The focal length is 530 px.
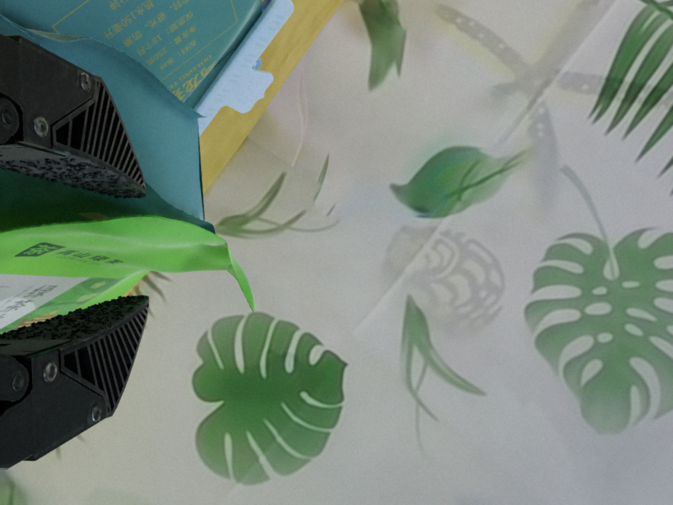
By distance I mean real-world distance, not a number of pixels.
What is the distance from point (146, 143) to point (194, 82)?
0.114 meters

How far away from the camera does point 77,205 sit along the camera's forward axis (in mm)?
231

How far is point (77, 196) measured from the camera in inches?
8.81

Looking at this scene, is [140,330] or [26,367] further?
[140,330]

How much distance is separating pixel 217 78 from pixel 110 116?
0.782 ft

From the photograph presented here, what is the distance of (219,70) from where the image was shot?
15.01 inches

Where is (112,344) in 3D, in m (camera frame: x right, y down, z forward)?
(-0.067, 0.027, 0.158)

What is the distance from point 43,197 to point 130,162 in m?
0.074

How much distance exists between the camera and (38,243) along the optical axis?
0.204 m

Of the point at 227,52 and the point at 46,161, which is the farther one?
the point at 227,52

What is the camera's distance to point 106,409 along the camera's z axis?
153 mm

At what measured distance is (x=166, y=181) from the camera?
0.251 m

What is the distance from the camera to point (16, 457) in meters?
0.115

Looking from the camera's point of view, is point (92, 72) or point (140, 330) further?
point (92, 72)

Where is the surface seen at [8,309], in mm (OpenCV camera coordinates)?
(-156, 27, 253)

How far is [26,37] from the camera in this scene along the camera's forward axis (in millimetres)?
161

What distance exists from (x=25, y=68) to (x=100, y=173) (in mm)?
45
